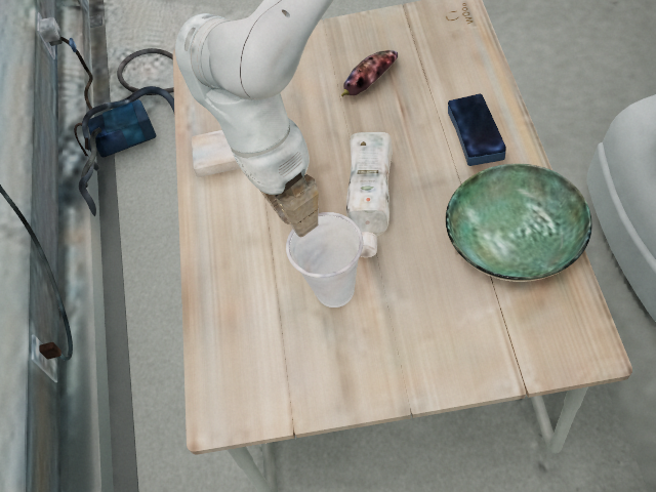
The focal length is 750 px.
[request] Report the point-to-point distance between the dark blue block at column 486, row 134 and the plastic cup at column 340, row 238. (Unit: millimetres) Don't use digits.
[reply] Three hundred twenty millimetres
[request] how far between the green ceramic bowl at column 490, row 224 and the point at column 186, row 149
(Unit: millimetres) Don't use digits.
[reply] Five hundred thirty-six millimetres
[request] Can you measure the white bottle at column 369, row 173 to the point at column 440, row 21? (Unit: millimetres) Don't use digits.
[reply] Four hundred twenty-seven millimetres
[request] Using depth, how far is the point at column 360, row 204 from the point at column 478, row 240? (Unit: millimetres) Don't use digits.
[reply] One hundred eighty-three millimetres
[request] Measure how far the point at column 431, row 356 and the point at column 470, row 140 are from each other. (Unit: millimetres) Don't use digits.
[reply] Three hundred sixty-seven millimetres
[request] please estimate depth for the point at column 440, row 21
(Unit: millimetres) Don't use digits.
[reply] One thousand four hundred four millimetres
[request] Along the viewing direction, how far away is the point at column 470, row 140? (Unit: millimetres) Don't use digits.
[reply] One thousand one hundred ninety-six millimetres
